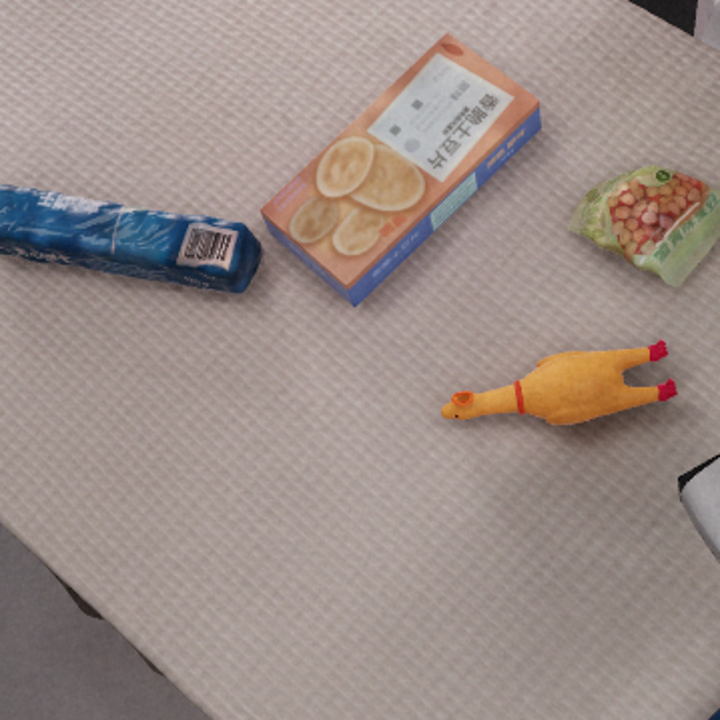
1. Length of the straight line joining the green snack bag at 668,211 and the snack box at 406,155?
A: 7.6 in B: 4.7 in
A
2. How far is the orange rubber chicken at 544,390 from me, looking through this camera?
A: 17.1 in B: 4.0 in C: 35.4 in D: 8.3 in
C
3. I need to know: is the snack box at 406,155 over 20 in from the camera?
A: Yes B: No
A
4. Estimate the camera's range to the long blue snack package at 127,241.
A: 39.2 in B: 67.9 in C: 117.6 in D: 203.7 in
A
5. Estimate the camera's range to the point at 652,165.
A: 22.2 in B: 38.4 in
B
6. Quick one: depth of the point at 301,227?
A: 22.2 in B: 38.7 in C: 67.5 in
B
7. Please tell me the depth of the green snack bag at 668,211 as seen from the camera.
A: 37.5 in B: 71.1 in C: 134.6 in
A
